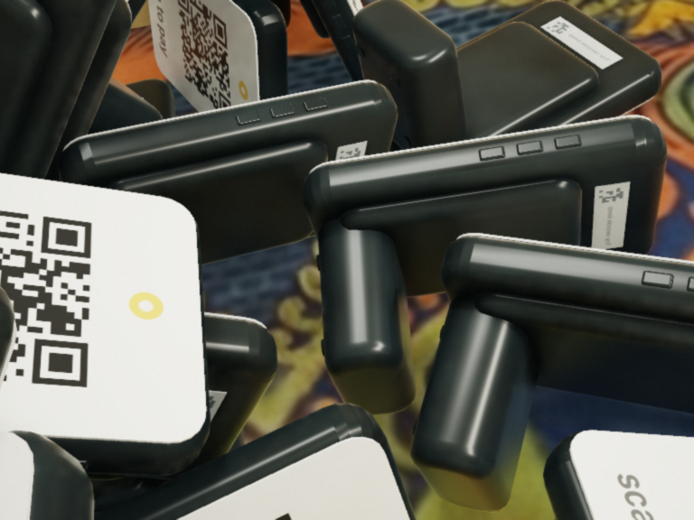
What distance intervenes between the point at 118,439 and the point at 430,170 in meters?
0.184

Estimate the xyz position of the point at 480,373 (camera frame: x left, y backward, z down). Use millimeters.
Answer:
(-49, -374, 42)

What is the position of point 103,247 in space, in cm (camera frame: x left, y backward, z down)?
(7.8, -32.8, -0.4)

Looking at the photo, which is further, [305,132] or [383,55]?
[383,55]

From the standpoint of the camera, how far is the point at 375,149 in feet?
1.572

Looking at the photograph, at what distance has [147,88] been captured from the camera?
0.632 meters

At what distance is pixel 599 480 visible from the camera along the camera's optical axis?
32.0cm

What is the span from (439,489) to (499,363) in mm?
59

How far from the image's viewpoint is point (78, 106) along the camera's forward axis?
0.427 m

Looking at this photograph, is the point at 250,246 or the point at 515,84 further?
the point at 515,84

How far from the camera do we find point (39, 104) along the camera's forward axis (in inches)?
15.97

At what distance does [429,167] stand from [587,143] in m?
0.064

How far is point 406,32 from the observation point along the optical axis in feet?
1.656

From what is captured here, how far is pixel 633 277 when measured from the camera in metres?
0.356

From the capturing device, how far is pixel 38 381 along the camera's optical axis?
0.289 metres

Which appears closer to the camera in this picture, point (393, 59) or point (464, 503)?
point (464, 503)

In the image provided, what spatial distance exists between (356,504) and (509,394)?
0.084 meters

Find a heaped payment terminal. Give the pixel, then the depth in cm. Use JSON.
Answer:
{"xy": [527, 297], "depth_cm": 37.7}
